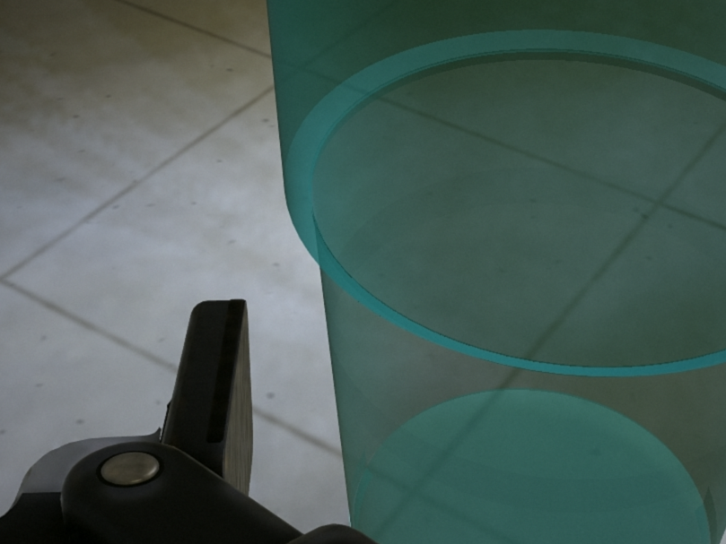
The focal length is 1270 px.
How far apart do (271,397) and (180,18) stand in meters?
0.157

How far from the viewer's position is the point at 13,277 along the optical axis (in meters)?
0.285

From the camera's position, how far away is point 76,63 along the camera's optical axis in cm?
35.4

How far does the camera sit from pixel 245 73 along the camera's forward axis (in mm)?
350

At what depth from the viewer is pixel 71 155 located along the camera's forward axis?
1.051ft

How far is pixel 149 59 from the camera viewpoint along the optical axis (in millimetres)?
355

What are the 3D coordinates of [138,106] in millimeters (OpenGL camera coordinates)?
(-58, 43, -337)

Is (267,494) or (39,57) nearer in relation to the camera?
(267,494)

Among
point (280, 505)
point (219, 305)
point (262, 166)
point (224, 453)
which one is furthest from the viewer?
point (262, 166)

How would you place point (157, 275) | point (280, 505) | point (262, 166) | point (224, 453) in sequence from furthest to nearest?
point (262, 166) → point (157, 275) → point (280, 505) → point (224, 453)

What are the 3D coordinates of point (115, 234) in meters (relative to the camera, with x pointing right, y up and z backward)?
(-0.057, 0.009, -0.296)

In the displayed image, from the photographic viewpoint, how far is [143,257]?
29.0 centimetres

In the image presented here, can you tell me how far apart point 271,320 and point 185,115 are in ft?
0.275

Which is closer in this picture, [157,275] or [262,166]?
[157,275]

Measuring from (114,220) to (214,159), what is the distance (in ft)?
0.106

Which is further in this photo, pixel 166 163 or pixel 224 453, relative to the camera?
pixel 166 163

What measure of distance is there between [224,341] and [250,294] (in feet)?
0.458

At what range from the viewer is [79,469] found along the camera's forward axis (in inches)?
4.38

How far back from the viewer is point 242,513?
105 mm

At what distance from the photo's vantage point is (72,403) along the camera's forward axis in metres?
0.255

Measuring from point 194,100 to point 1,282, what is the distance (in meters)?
0.081

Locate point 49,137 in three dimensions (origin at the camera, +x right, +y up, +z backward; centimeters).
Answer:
(-7.9, 3.4, -32.6)

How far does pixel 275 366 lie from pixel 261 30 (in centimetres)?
13.8
